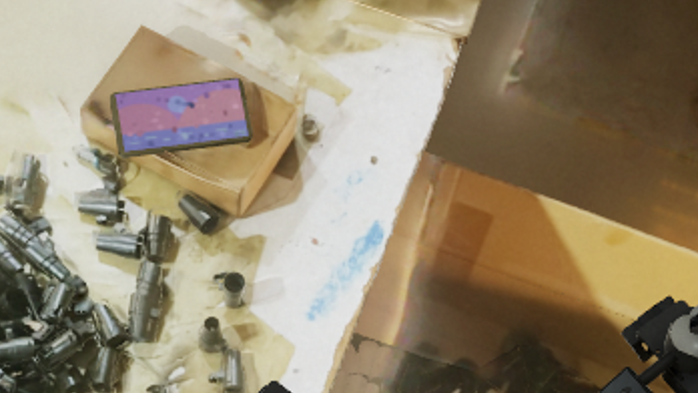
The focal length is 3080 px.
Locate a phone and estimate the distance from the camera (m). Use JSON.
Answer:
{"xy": [195, 117], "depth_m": 3.247}

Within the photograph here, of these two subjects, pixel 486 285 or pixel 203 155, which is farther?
pixel 486 285

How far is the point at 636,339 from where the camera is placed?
3.241 metres

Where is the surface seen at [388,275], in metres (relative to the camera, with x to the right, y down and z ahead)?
(0.047, 0.095, 3.673)

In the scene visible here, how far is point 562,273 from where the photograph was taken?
353.8 centimetres

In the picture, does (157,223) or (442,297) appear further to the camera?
(442,297)

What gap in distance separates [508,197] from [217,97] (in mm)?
411

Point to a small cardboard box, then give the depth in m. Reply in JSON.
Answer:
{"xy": [235, 177], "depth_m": 3.232}

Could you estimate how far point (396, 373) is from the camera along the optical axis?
3.669m

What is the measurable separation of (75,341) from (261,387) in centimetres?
21.5

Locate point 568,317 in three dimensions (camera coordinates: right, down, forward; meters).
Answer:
(0.257, 0.142, 3.593)

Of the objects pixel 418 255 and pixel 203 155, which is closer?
pixel 203 155

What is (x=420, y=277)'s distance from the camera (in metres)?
3.646

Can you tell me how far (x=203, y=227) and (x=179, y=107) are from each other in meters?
0.130

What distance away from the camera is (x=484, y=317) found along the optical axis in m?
3.674

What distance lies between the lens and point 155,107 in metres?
3.250

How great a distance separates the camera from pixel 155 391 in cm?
316.4

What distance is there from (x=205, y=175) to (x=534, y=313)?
1.844 ft

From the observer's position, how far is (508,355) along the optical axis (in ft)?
12.145
